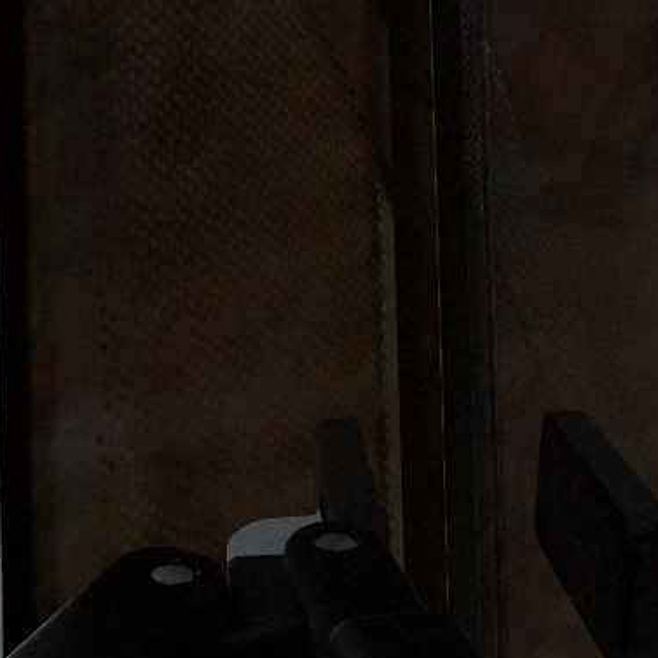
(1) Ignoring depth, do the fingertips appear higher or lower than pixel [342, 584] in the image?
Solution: Higher
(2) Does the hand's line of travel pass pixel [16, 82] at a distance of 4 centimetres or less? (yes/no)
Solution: No
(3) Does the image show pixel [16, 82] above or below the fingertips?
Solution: Above
